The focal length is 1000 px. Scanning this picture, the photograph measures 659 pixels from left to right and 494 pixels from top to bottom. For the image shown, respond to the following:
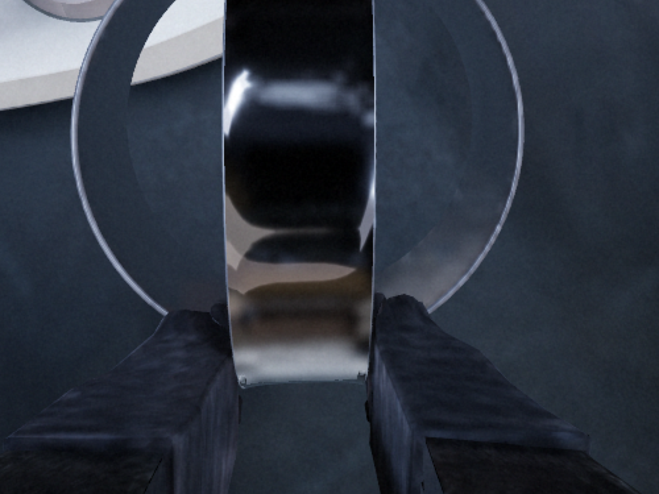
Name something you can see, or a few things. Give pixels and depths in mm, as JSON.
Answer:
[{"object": "steel biscuit cutter", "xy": [294, 54], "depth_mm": 84}]

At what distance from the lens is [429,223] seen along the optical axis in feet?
0.956

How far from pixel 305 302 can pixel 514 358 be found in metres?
0.220

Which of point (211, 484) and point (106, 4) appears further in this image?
point (106, 4)

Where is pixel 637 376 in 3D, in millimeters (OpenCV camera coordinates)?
(92, 39, 299)

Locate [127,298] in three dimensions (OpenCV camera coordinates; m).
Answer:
(-0.060, 0.015, 0.296)

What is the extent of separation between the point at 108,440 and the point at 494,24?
71 mm

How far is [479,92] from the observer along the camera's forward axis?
147 millimetres

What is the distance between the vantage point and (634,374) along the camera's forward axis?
0.982 ft

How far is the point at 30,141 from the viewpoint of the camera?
288 mm

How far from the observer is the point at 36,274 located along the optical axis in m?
0.294

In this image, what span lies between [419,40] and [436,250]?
149 mm

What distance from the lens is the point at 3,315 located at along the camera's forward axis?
0.296 meters

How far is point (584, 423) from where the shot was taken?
302mm

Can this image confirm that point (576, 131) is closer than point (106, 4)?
No

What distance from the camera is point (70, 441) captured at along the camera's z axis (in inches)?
2.95

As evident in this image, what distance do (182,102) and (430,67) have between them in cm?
7.1

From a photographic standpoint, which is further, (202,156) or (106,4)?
(202,156)
